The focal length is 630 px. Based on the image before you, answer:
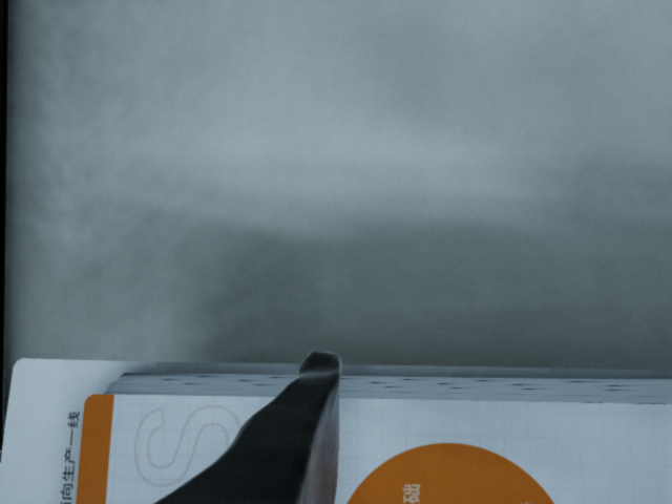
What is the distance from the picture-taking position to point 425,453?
0.14 metres

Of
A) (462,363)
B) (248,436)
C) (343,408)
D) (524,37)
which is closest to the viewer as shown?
(248,436)

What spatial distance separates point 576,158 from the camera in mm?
227

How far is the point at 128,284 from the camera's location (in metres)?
0.23

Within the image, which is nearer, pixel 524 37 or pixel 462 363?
pixel 462 363

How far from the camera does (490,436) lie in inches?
5.35

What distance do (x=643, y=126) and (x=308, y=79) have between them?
12.4 cm

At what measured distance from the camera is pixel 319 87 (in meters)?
0.24

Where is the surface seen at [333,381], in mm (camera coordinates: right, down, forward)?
(0, 21, 102)

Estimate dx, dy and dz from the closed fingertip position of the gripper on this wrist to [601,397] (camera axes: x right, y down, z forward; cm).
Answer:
(0.9, 0.5, 2.8)

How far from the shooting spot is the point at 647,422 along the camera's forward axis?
13.5 cm

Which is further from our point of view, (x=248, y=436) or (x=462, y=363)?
(x=462, y=363)

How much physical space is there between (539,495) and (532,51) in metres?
0.17

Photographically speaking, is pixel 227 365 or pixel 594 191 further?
pixel 594 191

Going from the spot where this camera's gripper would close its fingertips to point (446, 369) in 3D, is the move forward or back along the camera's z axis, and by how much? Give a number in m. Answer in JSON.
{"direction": "forward", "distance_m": 0.039}

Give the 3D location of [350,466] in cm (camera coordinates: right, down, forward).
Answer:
(0.3, 4.6, 13.6)

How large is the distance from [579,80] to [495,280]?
0.08 m

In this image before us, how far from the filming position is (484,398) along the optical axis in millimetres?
145

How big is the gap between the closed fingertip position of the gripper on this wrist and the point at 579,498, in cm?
2.9

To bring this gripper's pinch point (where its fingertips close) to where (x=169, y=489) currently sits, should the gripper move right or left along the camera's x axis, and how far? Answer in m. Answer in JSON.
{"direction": "left", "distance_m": 0.088}

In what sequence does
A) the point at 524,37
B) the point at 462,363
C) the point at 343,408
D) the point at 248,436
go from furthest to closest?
1. the point at 524,37
2. the point at 462,363
3. the point at 343,408
4. the point at 248,436

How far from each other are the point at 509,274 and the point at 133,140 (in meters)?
0.15

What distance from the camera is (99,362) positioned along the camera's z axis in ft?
0.52

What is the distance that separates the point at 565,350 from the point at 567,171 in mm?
64

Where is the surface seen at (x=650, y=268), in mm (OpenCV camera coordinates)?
(109, 6, 218)

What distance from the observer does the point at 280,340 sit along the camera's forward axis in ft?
0.72

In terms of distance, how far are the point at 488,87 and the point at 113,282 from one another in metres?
0.15
